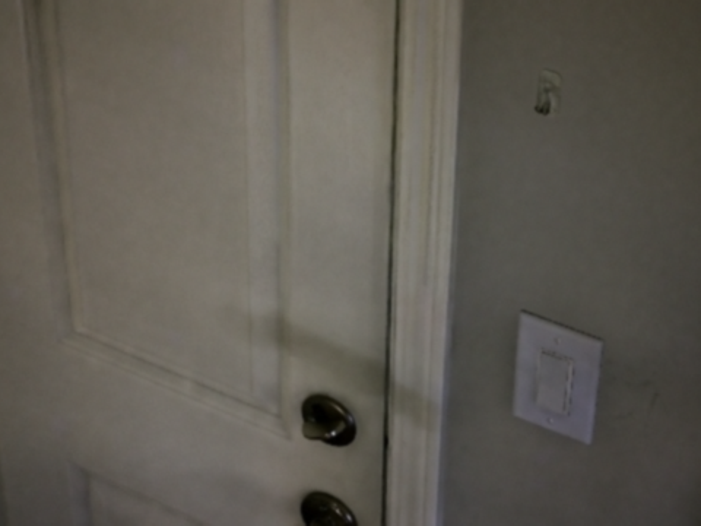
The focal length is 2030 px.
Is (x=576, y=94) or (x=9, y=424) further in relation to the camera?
(x=9, y=424)

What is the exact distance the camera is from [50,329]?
2.175 meters

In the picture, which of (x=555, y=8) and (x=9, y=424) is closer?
(x=555, y=8)

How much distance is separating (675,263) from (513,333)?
0.196 m

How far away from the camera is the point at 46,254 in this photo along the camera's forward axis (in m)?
2.108

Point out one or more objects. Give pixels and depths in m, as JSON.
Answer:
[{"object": "light switch rocker", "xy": [552, 398], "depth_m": 1.805}]

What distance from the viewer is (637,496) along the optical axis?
183.3cm

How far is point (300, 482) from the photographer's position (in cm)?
209.7

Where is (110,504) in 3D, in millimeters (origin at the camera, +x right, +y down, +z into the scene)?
(-272, 274, 2300)

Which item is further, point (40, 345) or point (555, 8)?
point (40, 345)

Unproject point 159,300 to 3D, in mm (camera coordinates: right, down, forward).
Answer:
(-192, 38, 2051)

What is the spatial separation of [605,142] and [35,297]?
0.767 m

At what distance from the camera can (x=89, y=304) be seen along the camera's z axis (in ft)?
6.939

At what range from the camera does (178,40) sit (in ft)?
6.012

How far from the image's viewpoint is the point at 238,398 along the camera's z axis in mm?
2088

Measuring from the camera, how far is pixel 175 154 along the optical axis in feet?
6.294

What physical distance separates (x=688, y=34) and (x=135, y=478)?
3.158ft

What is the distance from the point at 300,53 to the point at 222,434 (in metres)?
0.515
